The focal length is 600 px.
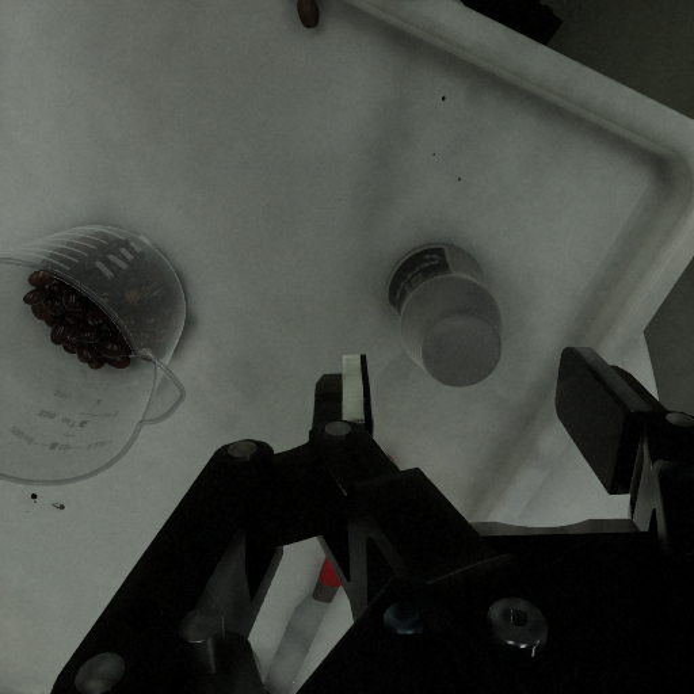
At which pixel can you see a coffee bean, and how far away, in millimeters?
[313,14], 223 millimeters

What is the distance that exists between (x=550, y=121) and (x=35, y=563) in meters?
0.341

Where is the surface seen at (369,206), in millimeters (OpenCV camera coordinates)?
(9, -60, 256)

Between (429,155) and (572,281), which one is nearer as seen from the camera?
(429,155)

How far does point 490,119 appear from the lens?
0.795 feet

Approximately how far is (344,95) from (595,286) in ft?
0.447

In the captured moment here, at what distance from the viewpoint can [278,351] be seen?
28.2 cm

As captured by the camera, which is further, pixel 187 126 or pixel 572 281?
pixel 572 281

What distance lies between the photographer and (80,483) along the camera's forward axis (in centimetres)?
31.1

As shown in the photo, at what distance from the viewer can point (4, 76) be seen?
9.28 inches

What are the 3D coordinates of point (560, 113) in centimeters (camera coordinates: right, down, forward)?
(8.5, -9.3, 23.9)

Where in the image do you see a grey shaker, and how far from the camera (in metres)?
(456, 302), 0.211 metres

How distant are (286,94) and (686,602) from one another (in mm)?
221

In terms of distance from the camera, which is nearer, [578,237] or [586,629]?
[586,629]

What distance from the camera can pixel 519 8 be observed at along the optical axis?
2.657ft

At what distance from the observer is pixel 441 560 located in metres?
0.081

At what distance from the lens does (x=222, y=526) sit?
0.318ft

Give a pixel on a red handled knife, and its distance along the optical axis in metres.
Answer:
(304, 628), 0.347 metres

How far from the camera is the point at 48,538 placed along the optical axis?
0.326m

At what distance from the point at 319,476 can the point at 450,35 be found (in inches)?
6.68
